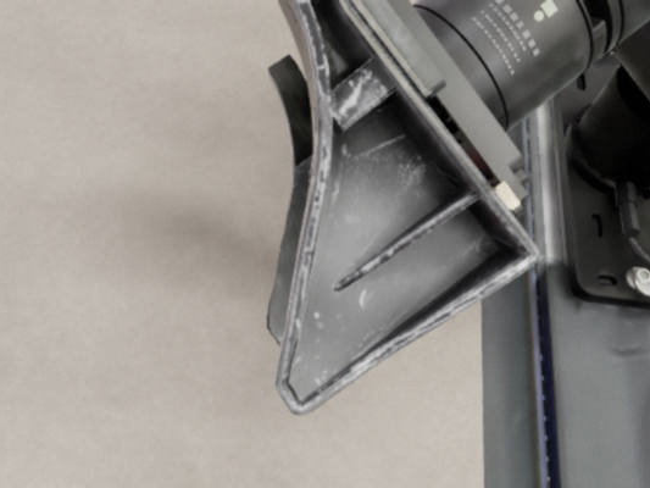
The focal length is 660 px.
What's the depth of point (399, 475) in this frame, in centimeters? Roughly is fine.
Roughly 33 centimetres.
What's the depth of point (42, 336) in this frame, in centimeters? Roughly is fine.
Roughly 34 centimetres.
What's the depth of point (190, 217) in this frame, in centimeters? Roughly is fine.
Roughly 38 centimetres.
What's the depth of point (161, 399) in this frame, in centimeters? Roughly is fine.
Roughly 33 centimetres.
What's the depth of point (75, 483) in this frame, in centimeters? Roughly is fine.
Roughly 31 centimetres.
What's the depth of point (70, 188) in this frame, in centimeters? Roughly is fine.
Roughly 38 centimetres.
